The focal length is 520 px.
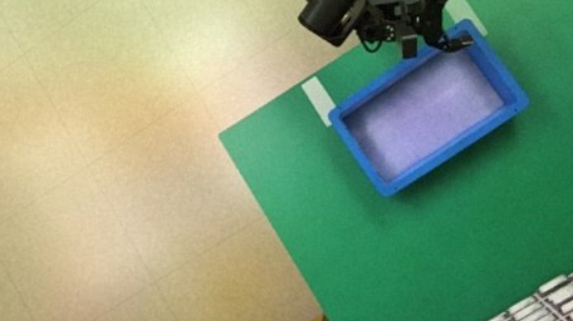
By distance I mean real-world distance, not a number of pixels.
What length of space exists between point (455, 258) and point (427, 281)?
0.086m

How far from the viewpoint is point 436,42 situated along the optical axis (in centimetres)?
101.7

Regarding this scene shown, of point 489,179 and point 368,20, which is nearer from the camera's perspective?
point 368,20

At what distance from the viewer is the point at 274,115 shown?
1.306 metres

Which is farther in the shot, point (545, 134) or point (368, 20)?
point (545, 134)

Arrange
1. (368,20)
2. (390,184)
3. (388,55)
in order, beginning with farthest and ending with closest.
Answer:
(388,55) > (390,184) > (368,20)

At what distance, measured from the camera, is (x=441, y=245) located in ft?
4.093

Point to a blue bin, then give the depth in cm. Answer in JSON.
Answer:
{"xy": [499, 84], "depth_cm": 116.2}

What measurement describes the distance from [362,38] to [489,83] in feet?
1.297

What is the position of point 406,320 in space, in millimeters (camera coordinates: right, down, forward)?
(293, 389, 1264)

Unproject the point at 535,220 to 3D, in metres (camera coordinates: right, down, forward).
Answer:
(0.584, 0.139, 1.213)

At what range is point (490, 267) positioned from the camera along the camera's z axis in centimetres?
123.1

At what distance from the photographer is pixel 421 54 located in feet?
3.769

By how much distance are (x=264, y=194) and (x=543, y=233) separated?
0.669 m

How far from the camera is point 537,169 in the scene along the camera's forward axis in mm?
1210

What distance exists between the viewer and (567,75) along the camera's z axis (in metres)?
1.195

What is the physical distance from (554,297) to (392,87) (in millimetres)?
581

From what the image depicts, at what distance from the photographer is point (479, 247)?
1.234 metres
